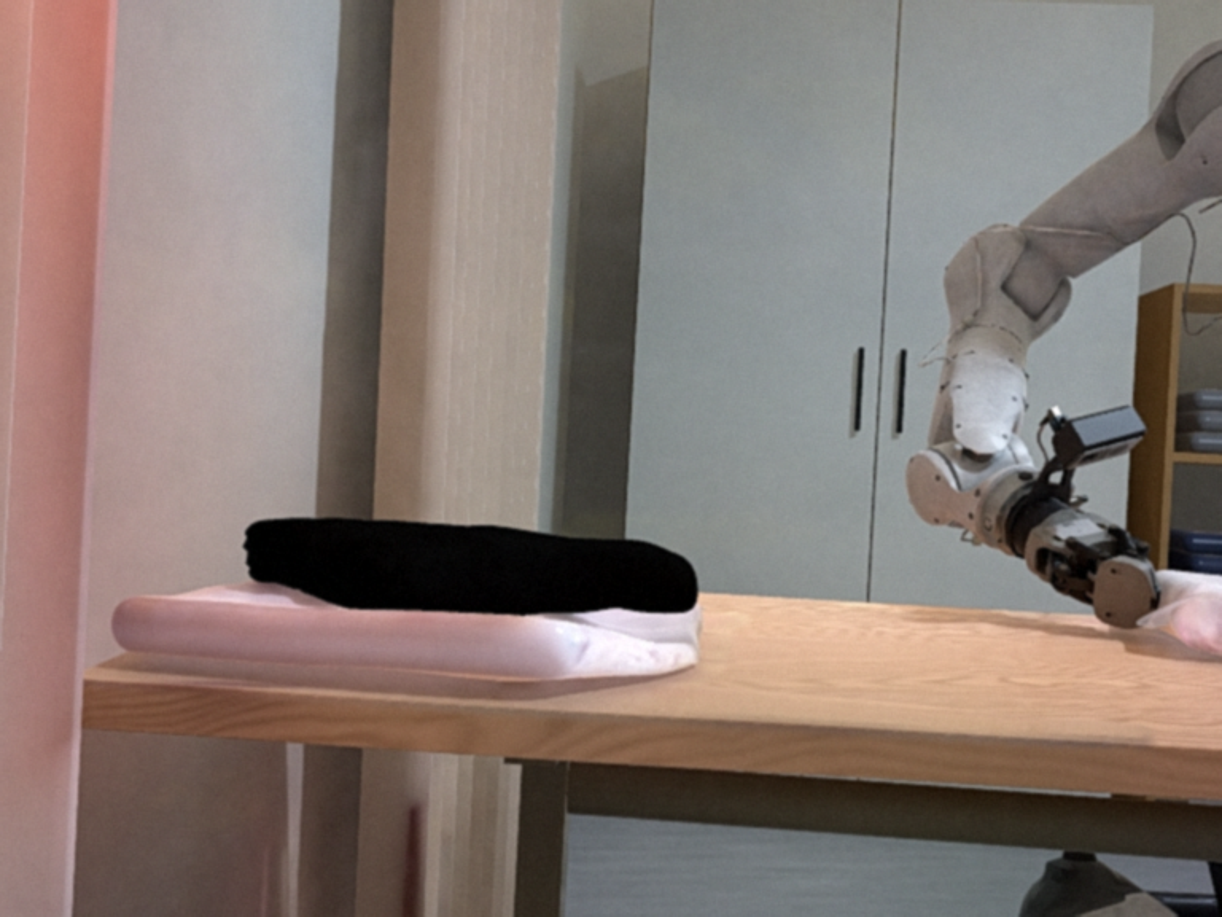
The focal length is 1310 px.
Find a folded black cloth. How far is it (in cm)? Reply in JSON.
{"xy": [502, 569], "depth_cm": 71.7}
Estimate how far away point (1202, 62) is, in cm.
126.4
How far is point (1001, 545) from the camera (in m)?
1.157
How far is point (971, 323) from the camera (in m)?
1.360
